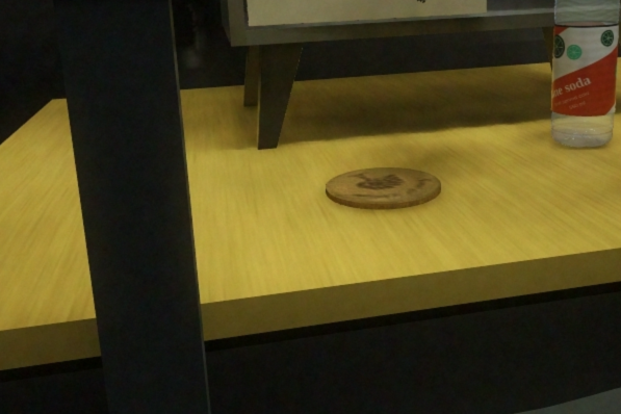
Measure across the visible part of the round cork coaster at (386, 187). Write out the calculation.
Real size ≈ 10.0 cm
Opposite edges: (325, 188), (441, 188)
Size in the image = 441 - 325 = 116 px
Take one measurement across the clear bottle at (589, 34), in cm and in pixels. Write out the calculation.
Real size ≈ 6.3 cm
Opposite edges: (553, 33), (618, 35)
Size in the image = √((618 - 553)² + (35 - 33)²) = 65 px
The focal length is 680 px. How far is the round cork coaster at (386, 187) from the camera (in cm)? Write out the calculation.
Distance from the camera = focal length · real size / size in the image = 680 · 10.0 / 116 = 58.6 cm
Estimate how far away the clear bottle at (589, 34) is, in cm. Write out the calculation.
Distance from the camera = focal length · real size / size in the image = 680 · 6.3 / 65 = 65.9 cm
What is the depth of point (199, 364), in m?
0.30
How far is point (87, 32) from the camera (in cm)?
26.2
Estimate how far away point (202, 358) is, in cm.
30.2
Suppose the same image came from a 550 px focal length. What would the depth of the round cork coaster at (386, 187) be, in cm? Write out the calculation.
Distance from the camera = focal length · real size / size in the image = 550 · 10.0 / 116 = 47.4 cm
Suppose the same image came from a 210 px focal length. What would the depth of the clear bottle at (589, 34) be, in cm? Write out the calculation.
Distance from the camera = focal length · real size / size in the image = 210 · 6.3 / 65 = 20.4 cm
